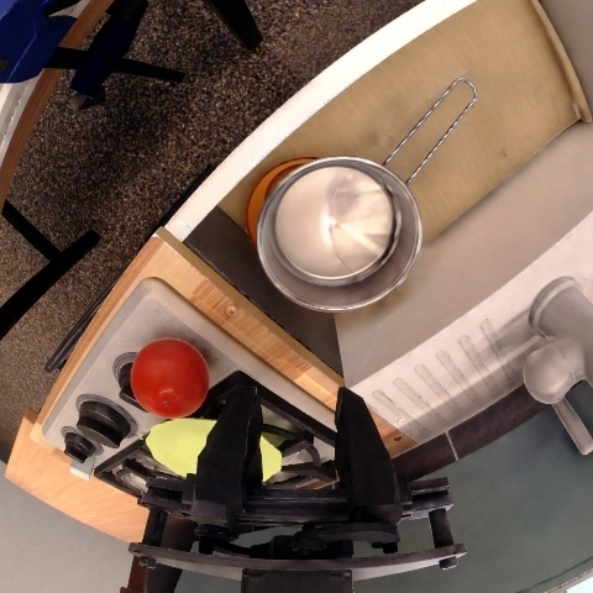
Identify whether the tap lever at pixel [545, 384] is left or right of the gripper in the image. right
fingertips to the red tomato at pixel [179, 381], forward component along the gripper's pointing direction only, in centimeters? 2.3
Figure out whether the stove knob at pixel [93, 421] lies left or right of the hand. left
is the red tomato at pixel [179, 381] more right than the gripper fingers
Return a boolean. false
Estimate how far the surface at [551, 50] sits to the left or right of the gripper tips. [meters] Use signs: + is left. -0.214
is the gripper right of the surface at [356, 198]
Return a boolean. false
